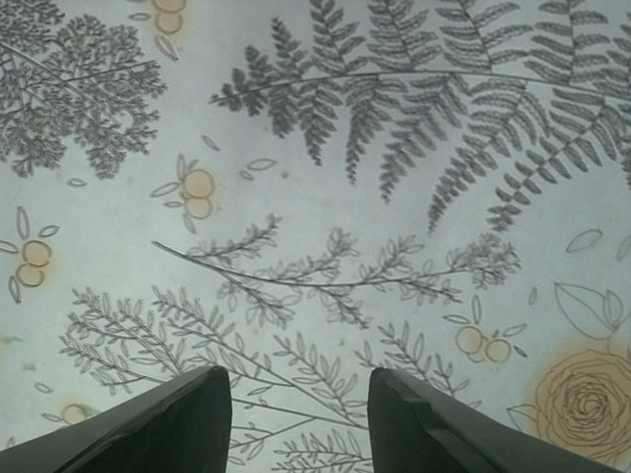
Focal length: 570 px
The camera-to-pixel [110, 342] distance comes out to 0.199 m.
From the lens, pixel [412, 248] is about 0.192 m away.
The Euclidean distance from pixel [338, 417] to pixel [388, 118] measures 0.104 m.
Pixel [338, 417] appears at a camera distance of 0.200 m.
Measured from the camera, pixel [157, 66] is 0.186 m away.
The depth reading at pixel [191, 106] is 0.188 m.
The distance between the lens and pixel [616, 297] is 0.192 m.
